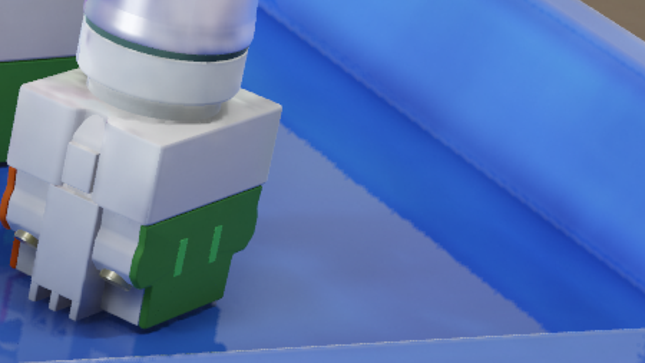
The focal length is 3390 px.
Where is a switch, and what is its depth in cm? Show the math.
Position in the image: (122, 161)
Endpoints: (64, 72), (280, 118)
Apparent size = sqrt((280 - 64)**2 + (118 - 72)**2) = 221 px
Physical size ~ 3.7 cm
Distance = focal length * physical size / apparent size = 3390 * 3.7 / 221 = 56.8 cm
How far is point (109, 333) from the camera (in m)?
0.559
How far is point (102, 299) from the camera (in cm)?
56.4
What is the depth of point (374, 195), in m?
0.643
